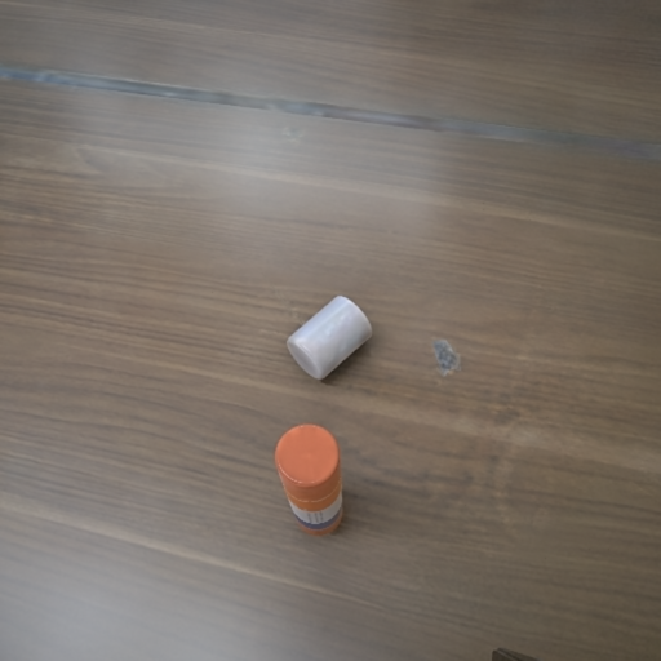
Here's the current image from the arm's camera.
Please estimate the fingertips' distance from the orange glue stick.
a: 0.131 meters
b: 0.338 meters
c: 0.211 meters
a: 0.131 meters

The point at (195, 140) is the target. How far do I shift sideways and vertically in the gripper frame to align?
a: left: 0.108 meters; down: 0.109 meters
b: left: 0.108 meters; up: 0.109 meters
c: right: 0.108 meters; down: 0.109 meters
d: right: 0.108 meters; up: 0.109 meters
b: left: 0.108 meters; up: 0.109 meters

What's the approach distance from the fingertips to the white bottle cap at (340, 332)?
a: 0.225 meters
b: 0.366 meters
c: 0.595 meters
a: 0.225 meters

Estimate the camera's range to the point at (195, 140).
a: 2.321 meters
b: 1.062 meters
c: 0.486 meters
c: 0.486 meters

